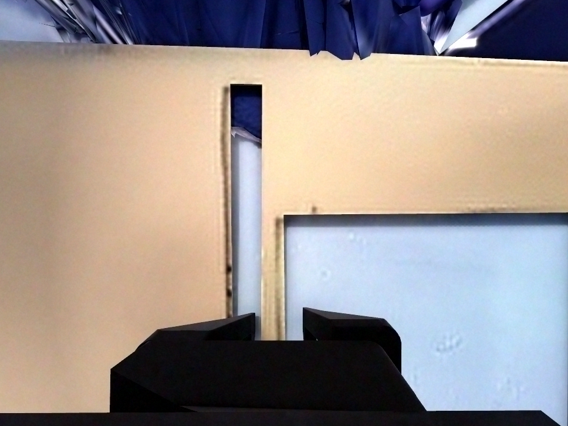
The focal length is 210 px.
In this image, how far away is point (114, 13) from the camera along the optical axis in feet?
0.392

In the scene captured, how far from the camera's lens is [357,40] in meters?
0.119

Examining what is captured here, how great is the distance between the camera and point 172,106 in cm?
12.7

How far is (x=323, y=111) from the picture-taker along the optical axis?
12.5 cm

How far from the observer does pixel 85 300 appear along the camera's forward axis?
5.23 inches

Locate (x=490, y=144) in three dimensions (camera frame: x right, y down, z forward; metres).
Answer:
(0.124, -0.041, 0.124)

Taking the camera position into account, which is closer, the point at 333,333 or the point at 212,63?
the point at 333,333

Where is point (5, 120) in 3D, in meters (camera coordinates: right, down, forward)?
(-0.167, -0.055, 0.129)

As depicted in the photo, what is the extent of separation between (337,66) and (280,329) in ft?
0.538

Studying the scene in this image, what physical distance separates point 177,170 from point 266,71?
0.079m

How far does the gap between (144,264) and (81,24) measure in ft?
0.482

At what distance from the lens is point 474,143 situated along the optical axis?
4.90 inches

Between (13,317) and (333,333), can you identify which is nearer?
(333,333)

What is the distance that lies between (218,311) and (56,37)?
20.9 centimetres

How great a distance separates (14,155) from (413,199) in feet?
0.797

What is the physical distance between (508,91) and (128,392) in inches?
8.54

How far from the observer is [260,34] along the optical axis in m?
0.120

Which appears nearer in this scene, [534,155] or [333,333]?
[333,333]

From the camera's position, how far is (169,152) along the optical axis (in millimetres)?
128

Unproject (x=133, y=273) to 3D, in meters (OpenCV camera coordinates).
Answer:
(-0.094, 0.038, 0.132)

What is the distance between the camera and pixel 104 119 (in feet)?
0.419
